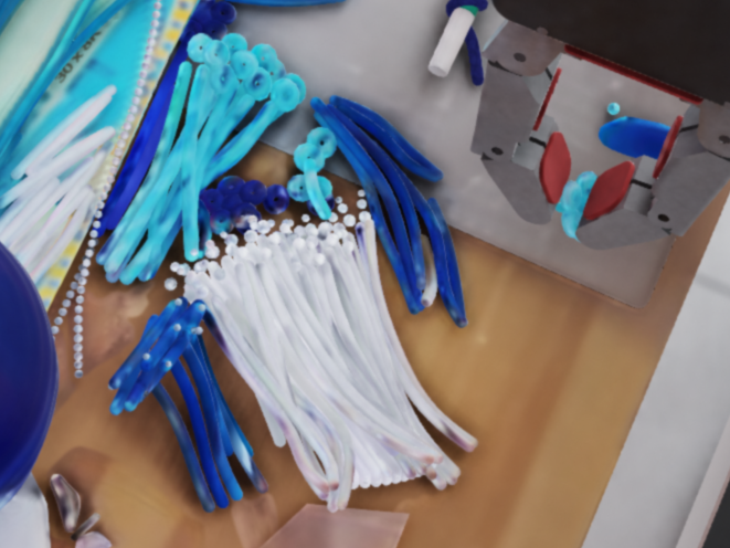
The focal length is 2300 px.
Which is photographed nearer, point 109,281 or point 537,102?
point 537,102

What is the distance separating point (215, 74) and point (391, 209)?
0.116m

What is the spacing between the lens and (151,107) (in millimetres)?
1231

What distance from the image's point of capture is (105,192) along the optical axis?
3.983 ft

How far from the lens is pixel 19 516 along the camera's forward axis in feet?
3.855

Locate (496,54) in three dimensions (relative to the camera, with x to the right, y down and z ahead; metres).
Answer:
(0.060, -0.101, 1.059)

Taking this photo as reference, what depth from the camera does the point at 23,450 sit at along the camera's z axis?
1101mm

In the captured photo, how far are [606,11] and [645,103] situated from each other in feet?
0.794

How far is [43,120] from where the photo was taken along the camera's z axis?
1.221 m

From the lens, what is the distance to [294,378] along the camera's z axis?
1163mm

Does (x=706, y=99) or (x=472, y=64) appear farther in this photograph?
(x=472, y=64)

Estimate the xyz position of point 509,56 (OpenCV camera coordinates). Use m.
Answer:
(0.066, -0.100, 1.057)

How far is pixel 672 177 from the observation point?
1.087 m

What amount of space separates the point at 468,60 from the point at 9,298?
30.3cm

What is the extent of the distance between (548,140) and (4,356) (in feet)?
0.939

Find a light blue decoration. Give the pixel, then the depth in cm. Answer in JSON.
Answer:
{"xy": [309, 193], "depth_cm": 120.8}

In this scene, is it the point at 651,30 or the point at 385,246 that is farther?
the point at 385,246

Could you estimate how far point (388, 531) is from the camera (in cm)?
118.1
